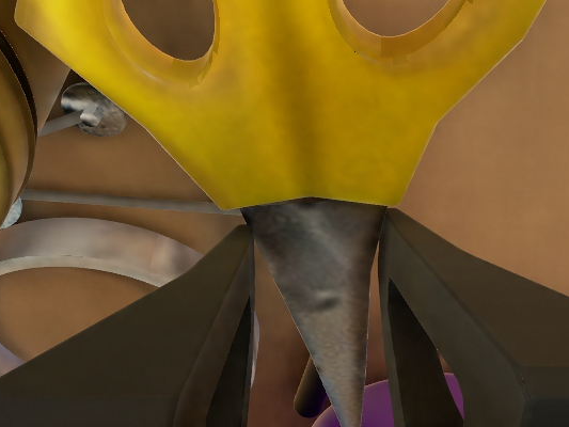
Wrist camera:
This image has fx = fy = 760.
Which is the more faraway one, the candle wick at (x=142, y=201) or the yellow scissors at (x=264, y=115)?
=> The candle wick
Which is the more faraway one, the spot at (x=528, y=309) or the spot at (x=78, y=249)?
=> The spot at (x=78, y=249)
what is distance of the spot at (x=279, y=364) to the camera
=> Roughly 25.2 cm
